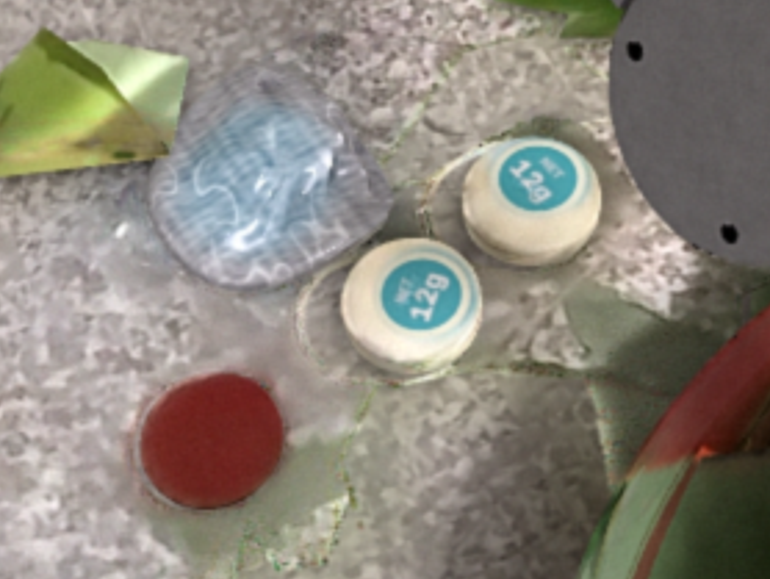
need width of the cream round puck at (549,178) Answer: 7.0 cm
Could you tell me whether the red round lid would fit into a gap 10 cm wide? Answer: Yep
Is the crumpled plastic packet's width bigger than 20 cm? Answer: Nope
